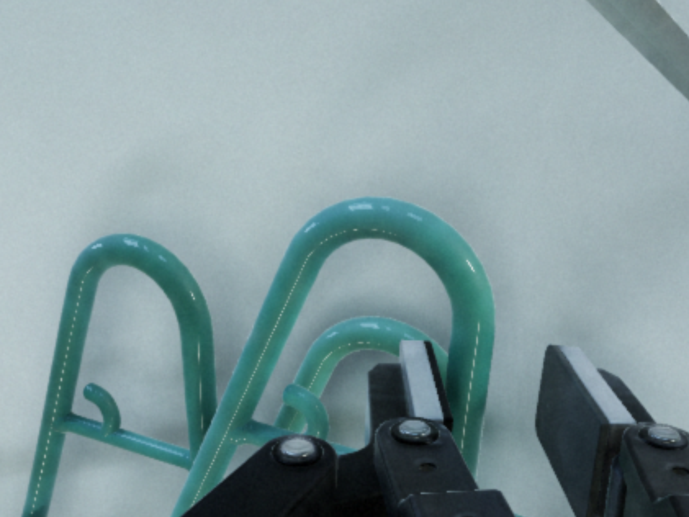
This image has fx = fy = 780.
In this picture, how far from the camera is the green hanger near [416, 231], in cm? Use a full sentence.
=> The depth of the green hanger near [416, 231] is 14.8 cm.
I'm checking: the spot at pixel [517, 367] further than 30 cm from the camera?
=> no
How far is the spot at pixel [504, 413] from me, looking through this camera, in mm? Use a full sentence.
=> The range from the camera to the spot at pixel [504, 413] is 190 mm.
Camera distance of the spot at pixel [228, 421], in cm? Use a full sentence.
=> In this image, the depth of the spot at pixel [228, 421] is roughly 18.1 cm.
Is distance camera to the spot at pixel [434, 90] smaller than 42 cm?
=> yes
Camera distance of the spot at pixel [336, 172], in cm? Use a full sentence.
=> Seen from the camera, the spot at pixel [336, 172] lies at a depth of 19.2 cm.
